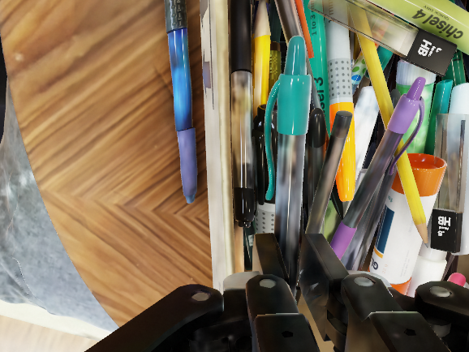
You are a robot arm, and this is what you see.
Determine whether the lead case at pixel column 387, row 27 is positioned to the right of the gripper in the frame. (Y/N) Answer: Y
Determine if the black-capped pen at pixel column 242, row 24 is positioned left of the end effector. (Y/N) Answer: Y
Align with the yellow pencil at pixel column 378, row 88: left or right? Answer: right
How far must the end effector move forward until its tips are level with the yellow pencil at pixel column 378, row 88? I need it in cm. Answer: 9.5 cm
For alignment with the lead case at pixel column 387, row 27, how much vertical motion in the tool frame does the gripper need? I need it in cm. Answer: 8.1 cm up
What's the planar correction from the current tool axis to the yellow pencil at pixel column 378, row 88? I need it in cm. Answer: 6.1 cm right and 5.2 cm up
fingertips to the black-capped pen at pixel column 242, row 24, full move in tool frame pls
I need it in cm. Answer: 1.1 cm left, 8.1 cm up and 9.0 cm forward
